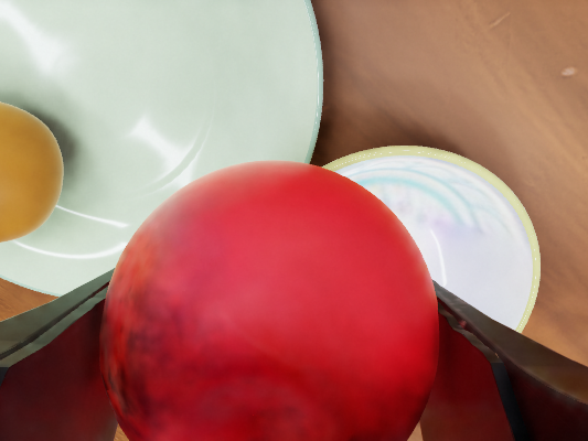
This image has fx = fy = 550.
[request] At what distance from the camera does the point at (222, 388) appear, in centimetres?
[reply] 9.4 cm.
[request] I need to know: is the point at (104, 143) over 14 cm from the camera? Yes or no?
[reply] Yes.
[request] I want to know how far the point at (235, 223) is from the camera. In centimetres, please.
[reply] 10.1 cm.
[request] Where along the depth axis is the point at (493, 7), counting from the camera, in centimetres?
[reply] 21.9 cm.
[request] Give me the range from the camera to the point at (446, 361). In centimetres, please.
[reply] 11.2 cm.
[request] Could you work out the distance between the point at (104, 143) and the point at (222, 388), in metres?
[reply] 0.161 m.
